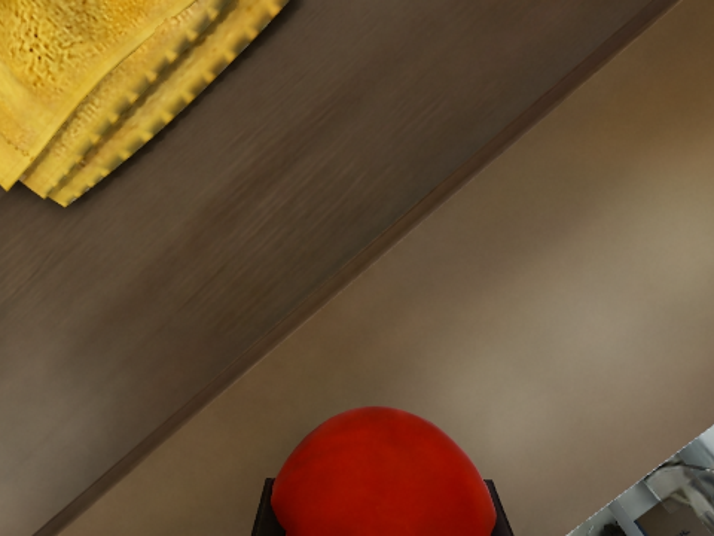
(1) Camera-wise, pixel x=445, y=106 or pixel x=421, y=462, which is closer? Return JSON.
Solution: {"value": "pixel x=421, y=462"}
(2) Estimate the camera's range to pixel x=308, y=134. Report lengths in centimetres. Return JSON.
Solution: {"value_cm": 29.7}
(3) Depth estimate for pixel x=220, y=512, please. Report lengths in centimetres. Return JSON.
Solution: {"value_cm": 21.0}
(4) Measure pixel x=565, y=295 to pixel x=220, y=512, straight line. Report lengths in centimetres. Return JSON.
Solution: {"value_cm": 14.3}
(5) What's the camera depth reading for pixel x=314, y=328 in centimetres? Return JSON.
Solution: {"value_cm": 19.1}
